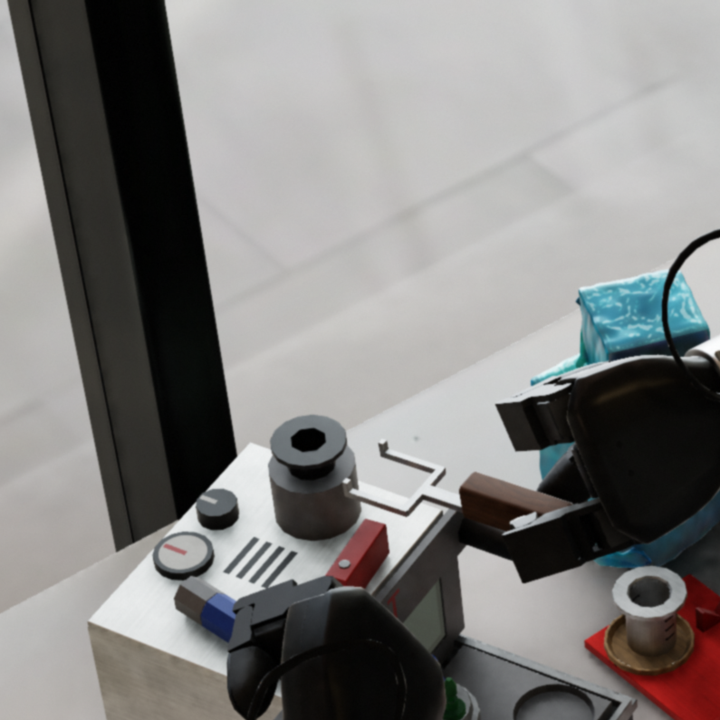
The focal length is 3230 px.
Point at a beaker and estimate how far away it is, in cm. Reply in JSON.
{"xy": [650, 597], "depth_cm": 177.5}
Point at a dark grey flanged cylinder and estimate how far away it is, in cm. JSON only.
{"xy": [307, 446], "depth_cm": 170.8}
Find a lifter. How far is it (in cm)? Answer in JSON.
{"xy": [476, 489], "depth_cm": 163.1}
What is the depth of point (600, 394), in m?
1.529
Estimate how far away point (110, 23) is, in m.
1.719
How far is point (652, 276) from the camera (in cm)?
179.6
